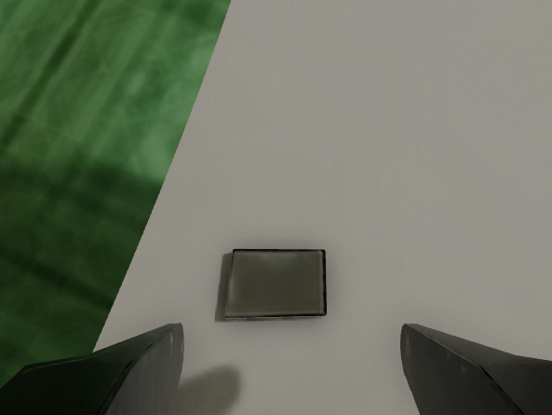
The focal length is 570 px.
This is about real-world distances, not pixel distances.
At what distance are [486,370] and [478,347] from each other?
0.013 m

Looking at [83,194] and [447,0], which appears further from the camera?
[83,194]

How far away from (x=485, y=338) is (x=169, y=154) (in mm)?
326

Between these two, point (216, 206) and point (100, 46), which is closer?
point (216, 206)

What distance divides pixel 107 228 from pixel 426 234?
31.4 centimetres

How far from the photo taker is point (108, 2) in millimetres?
456

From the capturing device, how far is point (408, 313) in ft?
0.433

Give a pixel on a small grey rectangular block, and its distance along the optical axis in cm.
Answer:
[282, 289], 13.0 cm

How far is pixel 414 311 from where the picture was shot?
5.21 inches

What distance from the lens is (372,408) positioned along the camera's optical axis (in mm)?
127

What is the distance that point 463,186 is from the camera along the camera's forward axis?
0.140 m

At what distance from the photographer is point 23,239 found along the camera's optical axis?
1.331 feet

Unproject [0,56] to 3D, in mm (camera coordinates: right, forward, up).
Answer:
(-217, 443, 119)

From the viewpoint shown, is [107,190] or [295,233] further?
[107,190]

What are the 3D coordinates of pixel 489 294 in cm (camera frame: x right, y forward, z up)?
(5.0, 13.3, -2.0)

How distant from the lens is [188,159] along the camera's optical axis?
0.142 m

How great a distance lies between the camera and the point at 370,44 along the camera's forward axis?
0.150m

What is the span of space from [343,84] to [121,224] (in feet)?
0.969
